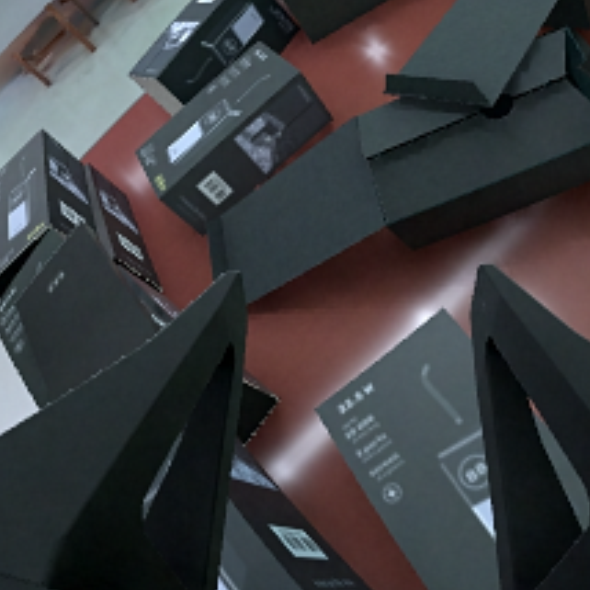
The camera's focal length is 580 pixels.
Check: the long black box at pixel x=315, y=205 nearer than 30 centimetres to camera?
no
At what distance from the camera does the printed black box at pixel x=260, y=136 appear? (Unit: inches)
21 inches
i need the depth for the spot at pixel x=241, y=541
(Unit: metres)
0.25 metres
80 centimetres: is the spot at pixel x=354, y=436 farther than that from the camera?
no
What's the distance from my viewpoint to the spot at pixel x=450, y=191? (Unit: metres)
0.37 metres
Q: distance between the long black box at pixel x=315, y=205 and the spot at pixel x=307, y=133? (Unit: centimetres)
15 centimetres
